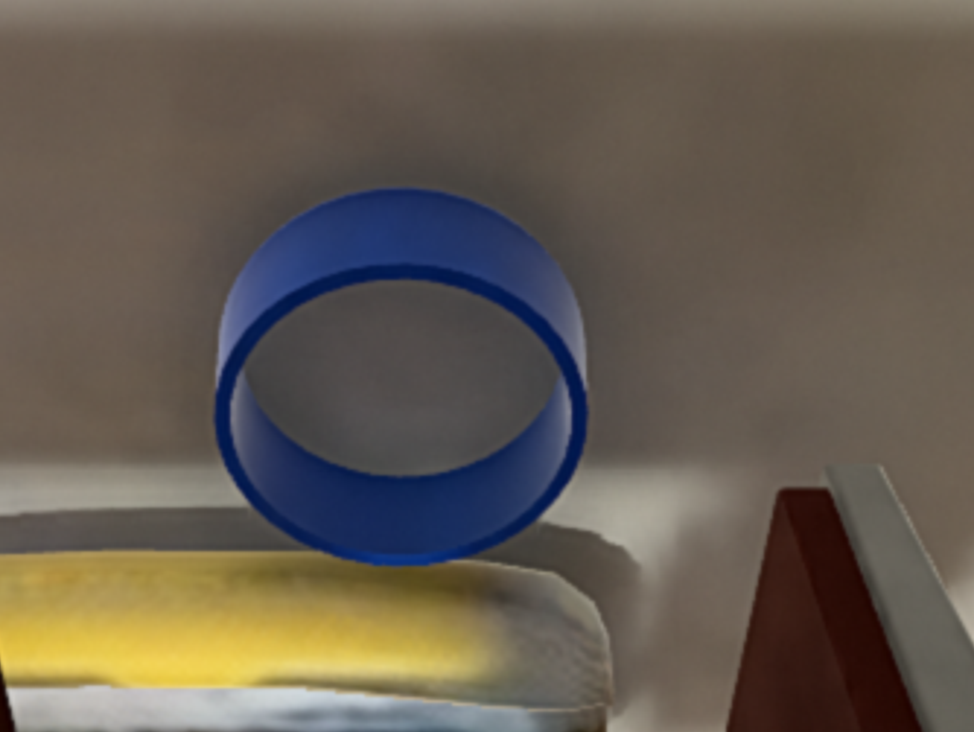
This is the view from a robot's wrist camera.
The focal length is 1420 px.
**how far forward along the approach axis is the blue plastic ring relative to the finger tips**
approximately 36 millimeters

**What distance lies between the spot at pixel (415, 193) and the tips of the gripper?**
approximately 41 millimeters

